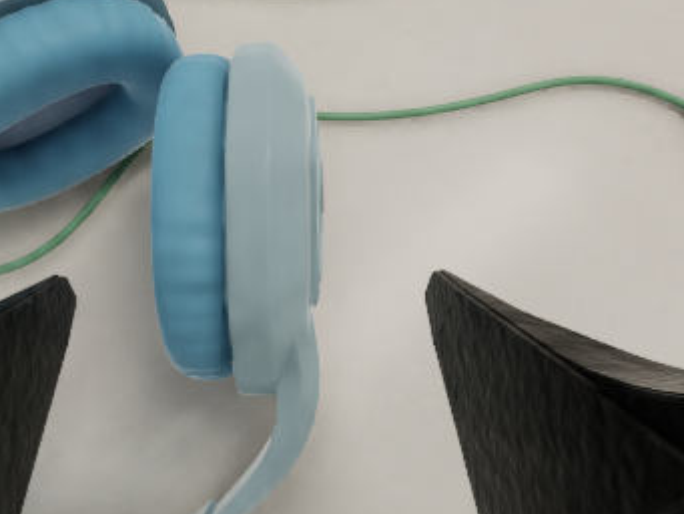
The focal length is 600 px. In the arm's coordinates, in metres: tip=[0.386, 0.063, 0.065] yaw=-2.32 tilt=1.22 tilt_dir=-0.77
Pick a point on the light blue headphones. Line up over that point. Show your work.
Light blue headphones: pixel (245, 193)
Going straight down, the gripper lands at: (244, 273)
Gap right in the image ≈ 0.001 m
Gap up in the image ≈ 0.020 m
Image right, in the arm's axes = (cos(yaw), sin(yaw)) = (cos(-2.32), sin(-2.32)) = (-0.681, -0.732)
Image up, in the arm's axes = (-sin(yaw), cos(yaw)) = (0.732, -0.681)
Move = gap right · image right + gap up · image up = 0.001 · (-0.681, -0.732) + 0.020 · (0.732, -0.681) = (0.014, -0.014) m
Target = tip + move = (0.386, 0.063) + (0.014, -0.014) = (0.400, 0.049) m
Length of the move = √(0.014² + (-0.014)²) = 0.01980 m
Already lined up (within 0.02 m)? 0.01980 < 0.02, so yes
